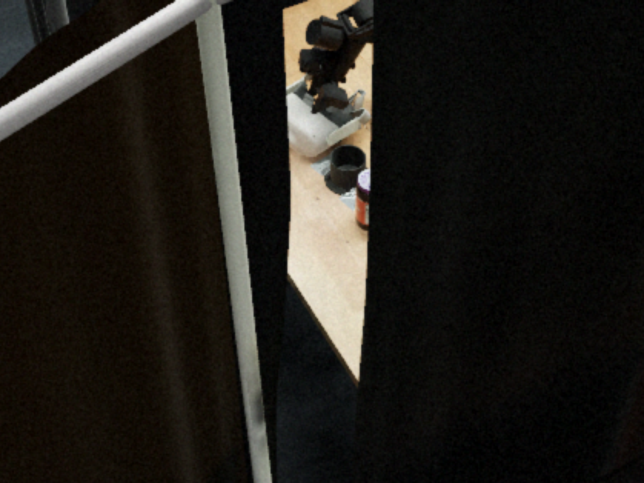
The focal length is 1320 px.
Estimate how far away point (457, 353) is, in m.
2.302
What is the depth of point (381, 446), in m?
2.333
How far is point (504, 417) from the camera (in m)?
2.577
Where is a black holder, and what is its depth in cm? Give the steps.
Position in the image: (348, 169)
Edges: (330, 189), (358, 147)
Apparent size = sqrt((358 - 330)^2 + (189 - 147)^2) = 50 px
Actual size: about 11.0 cm
Depth = focal length * actual size / apparent size = 1320 * 11.0 / 50 = 290.4 cm
